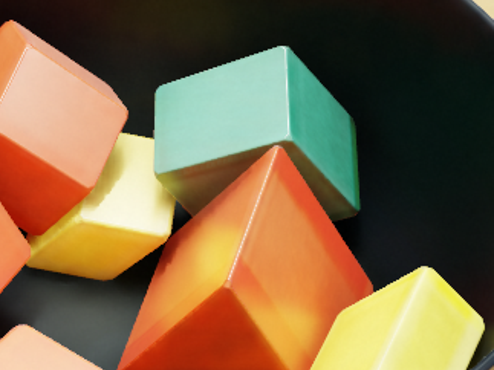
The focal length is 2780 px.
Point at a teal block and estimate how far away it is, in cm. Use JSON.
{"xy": [195, 109], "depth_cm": 59.1}
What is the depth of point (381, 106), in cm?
60.6
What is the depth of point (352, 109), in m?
0.61
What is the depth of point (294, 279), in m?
0.57
